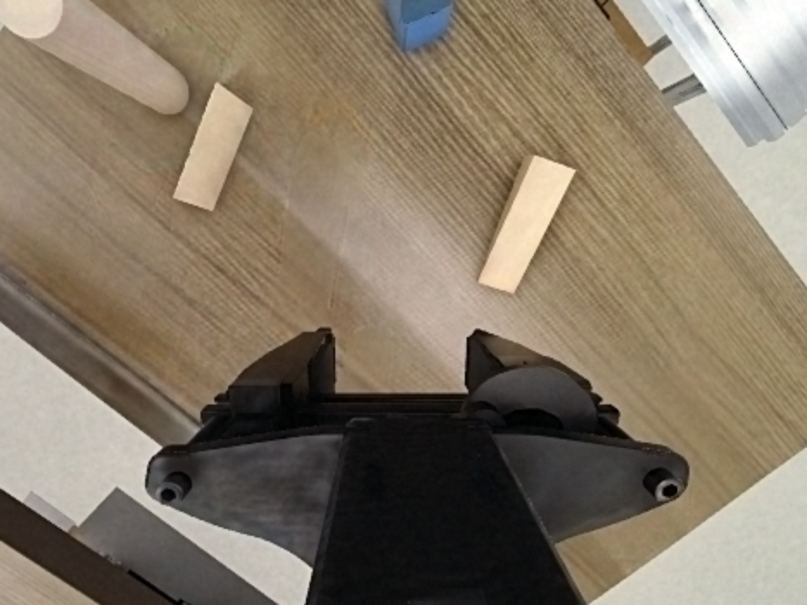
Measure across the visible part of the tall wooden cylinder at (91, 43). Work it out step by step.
Physical size ≈ 2.8 cm
Edge pixels: (78, 69), (107, 15)
Size in pixels = √((107 − 78)² + (69 − 15)²) = 61 px
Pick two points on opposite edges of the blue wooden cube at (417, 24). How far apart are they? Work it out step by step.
Physical size ≈ 3.4 cm
Edge pixels: (392, 23), (447, 27)
Size in pixels = √((447 − 392)² + (27 − 23)²) = 55 px
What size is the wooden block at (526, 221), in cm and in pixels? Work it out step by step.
Physical size ≈ 8.9 cm
Edge pixels: (500, 290), (550, 161)
Size in pixels = √((550 − 500)² + (290 − 161)²) = 138 px
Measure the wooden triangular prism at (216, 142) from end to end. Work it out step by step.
Physical size ≈ 7.4 cm
Edge pixels: (193, 204), (234, 95)
Size in pixels = √((234 − 193)² + (204 − 95)²) = 116 px
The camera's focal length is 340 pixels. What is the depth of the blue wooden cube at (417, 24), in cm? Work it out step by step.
Distance from the camera = focal length × physical size ÷ size in pixels = 340 × 3.4 ÷ 55 = 21.0 cm
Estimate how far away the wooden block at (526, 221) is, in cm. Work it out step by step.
Distance from the camera = focal length × physical size ÷ size in pixels = 340 × 8.9 ÷ 138 = 21.9 cm
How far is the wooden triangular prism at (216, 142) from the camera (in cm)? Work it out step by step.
Distance from the camera = focal length × physical size ÷ size in pixels = 340 × 7.4 ÷ 116 = 21.7 cm
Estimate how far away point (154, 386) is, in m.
0.267
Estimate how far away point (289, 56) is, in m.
0.220
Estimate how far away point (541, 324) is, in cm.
25.9
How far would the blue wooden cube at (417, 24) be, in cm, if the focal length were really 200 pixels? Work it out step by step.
Distance from the camera = focal length × physical size ÷ size in pixels = 200 × 3.4 ÷ 55 = 12.4 cm
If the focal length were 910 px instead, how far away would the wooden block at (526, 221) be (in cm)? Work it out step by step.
Distance from the camera = focal length × physical size ÷ size in pixels = 910 × 8.9 ÷ 138 = 58.7 cm
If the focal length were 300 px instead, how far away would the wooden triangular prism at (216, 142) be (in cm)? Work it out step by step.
Distance from the camera = focal length × physical size ÷ size in pixels = 300 × 7.4 ÷ 116 = 19.1 cm
